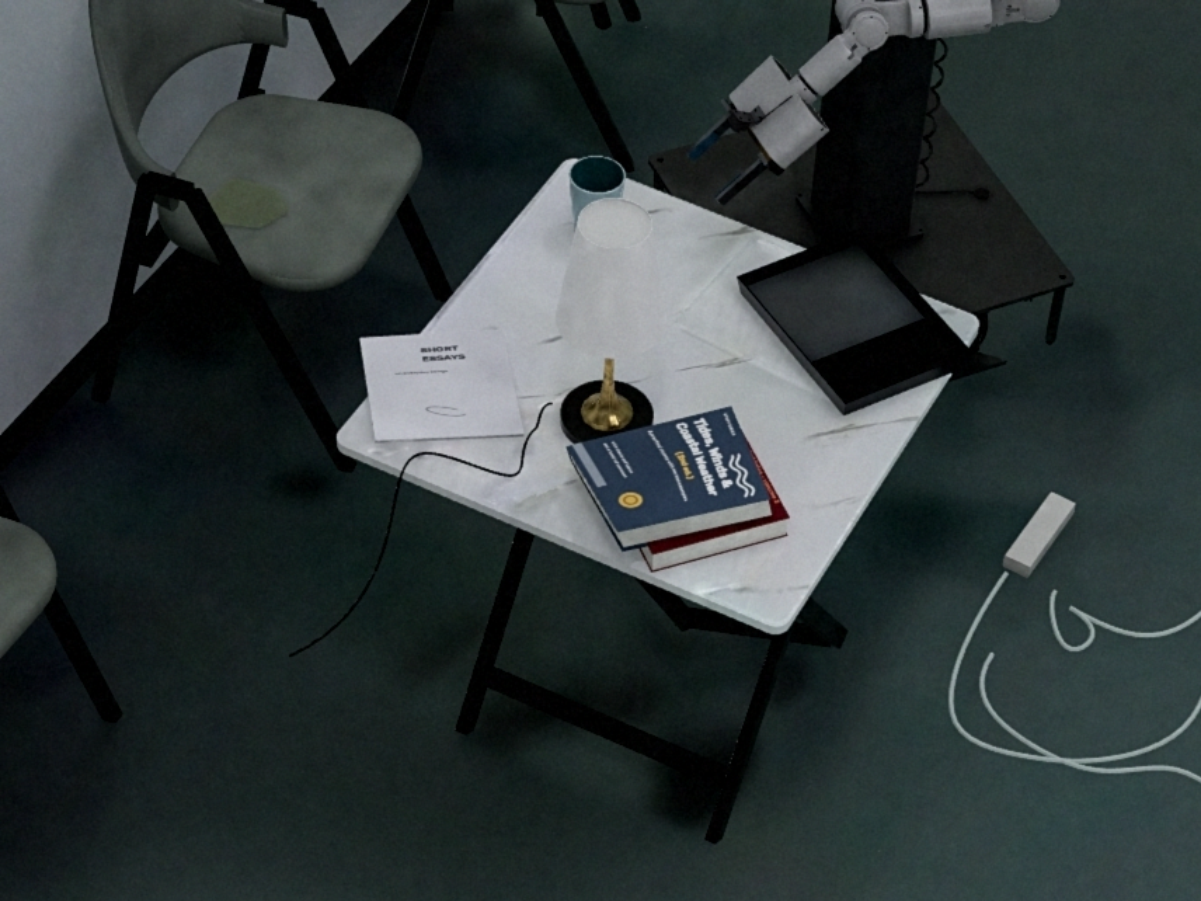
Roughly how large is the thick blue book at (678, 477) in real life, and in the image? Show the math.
Actual span ≈ 23.5 cm
Edge pixels: (593, 499), (753, 459)
Span in pixels = √((753 − 593)² + (499 − 459)²) = 165 px
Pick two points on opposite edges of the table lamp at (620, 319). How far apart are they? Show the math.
Actual span ≈ 15.2 cm
Edge pixels: (555, 322), (666, 318)
Span in pixels = √((666 − 555)² + (322 − 318)²) = 111 px
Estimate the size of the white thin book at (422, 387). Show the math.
Actual span ≈ 20.7 cm
Edge pixels: (367, 391), (513, 382)
Span in pixels = √((513 − 367)² + (391 − 382)²) = 146 px
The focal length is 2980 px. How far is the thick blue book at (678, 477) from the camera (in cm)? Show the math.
Distance from the camera = focal length × actual span ÷ span in pixels = 2980 × 23.5 ÷ 165 = 424.4 cm
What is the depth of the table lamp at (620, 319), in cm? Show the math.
Distance from the camera = focal length × actual span ÷ span in pixels = 2980 × 15.2 ÷ 111 = 408.1 cm
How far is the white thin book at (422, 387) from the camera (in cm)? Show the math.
Distance from the camera = focal length × actual span ÷ span in pixels = 2980 × 20.7 ÷ 146 = 422.5 cm
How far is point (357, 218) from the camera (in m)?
4.952
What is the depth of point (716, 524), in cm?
410.7
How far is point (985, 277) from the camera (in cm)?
521.3
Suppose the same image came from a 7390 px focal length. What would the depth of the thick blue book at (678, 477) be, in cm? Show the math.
Distance from the camera = focal length × actual span ÷ span in pixels = 7390 × 23.5 ÷ 165 = 1052.5 cm
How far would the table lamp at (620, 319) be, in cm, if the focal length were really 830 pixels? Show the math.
Distance from the camera = focal length × actual span ÷ span in pixels = 830 × 15.2 ÷ 111 = 113.7 cm
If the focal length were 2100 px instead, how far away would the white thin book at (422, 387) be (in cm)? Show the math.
Distance from the camera = focal length × actual span ÷ span in pixels = 2100 × 20.7 ÷ 146 = 297.7 cm
